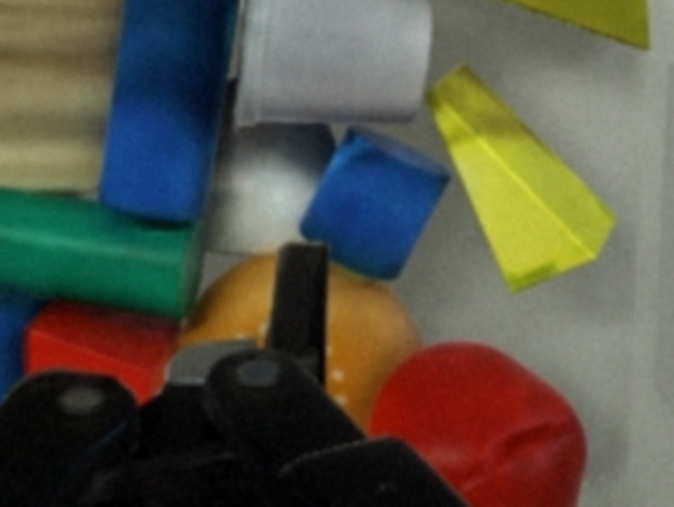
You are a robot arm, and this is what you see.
The camera depth at the natural wood block located at 1,31 is 29.4 cm.
The range from the camera to pixel 374,311 is 30.3 cm.
The 3D distance between the white coffee pod located at 372,74 and pixel 334,392 comes to 9.0 cm.
Along the camera's viewing axis, the small blue block located at 377,205 is 28.3 cm out.
The vector from the green cylinder located at 157,281 to the natural wood block located at 1,31 has a length of 8.0 cm.
Seen from the camera, the green cylinder located at 157,281 lies at a depth of 29.1 cm.
The estimated depth of the yellow toy wedge located at 523,225 from the camera is 27.9 cm.
The white coffee pod located at 372,74 is at a depth of 26.3 cm.
